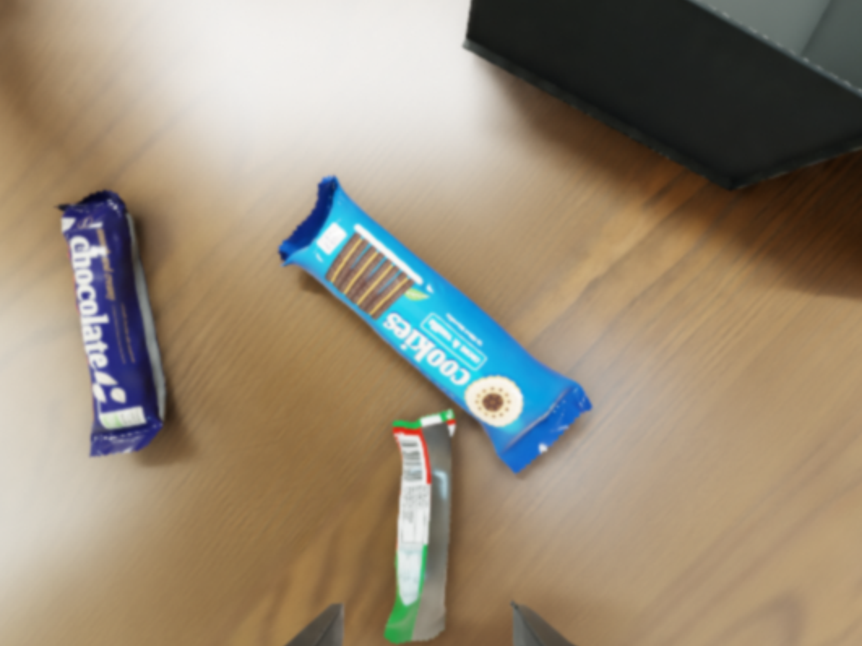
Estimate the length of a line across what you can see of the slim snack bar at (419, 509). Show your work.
Actual size ≈ 13.5 cm
Endpoints: (414, 641), (424, 417)
Size in the image = √((424 − 414)² + (641 − 417)²) = 224 px
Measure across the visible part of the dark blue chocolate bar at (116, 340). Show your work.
Actual size ≈ 14.5 cm
Endpoints: (95, 193), (132, 450)
Size in the image = √((132 − 95)² + (450 − 193)²) = 260 px
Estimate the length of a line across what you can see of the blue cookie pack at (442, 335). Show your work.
Actual size ≈ 17.8 cm
Endpoints: (308, 216), (558, 439)
Size in the image = √((558 − 308)² + (439 − 216)²) = 335 px
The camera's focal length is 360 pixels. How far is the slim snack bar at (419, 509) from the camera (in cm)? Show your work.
Depth = focal length × actual size ÷ size in the image = 360 × 13.5 ÷ 224 = 21.7 cm
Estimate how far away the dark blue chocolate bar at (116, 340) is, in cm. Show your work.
Depth = focal length × actual size ÷ size in the image = 360 × 14.5 ÷ 260 = 20.1 cm
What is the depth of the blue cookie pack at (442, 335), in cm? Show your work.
Depth = focal length × actual size ÷ size in the image = 360 × 17.8 ÷ 335 = 19.1 cm
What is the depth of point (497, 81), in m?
0.21
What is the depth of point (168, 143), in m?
0.21
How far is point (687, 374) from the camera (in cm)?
22.3
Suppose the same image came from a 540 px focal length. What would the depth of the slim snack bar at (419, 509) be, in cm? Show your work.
Depth = focal length × actual size ÷ size in the image = 540 × 13.5 ÷ 224 = 32.5 cm
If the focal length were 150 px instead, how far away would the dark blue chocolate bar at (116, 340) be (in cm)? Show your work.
Depth = focal length × actual size ÷ size in the image = 150 × 14.5 ÷ 260 = 8.4 cm
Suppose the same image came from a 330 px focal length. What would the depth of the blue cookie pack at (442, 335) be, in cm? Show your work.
Depth = focal length × actual size ÷ size in the image = 330 × 17.8 ÷ 335 = 17.5 cm
